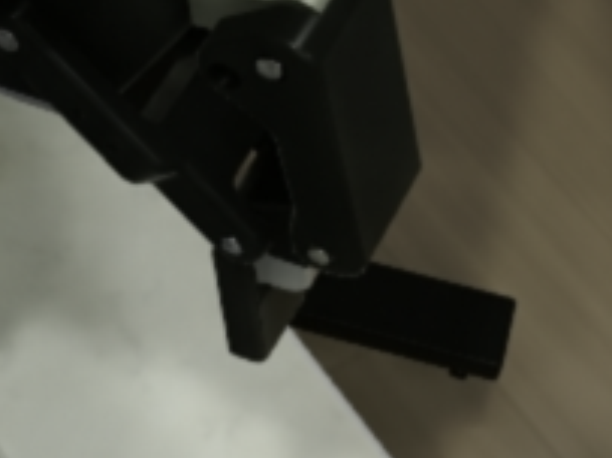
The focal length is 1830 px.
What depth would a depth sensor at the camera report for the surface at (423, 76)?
1.779 metres
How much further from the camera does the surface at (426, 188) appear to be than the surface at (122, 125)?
1.393 metres
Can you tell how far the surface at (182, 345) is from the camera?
0.544 metres
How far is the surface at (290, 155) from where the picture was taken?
0.306 metres
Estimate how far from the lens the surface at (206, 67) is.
0.297 metres
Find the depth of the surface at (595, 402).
1.612 metres
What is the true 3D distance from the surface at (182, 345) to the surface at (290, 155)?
0.245 metres
